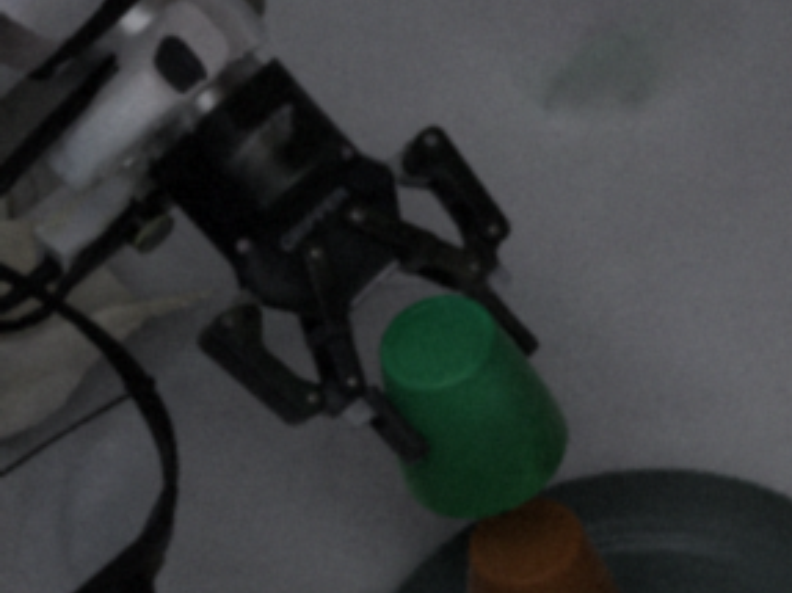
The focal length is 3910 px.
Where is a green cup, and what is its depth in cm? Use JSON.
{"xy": [456, 362], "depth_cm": 165.3}
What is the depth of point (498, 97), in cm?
208.3
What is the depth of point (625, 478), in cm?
183.6
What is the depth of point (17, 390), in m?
1.949
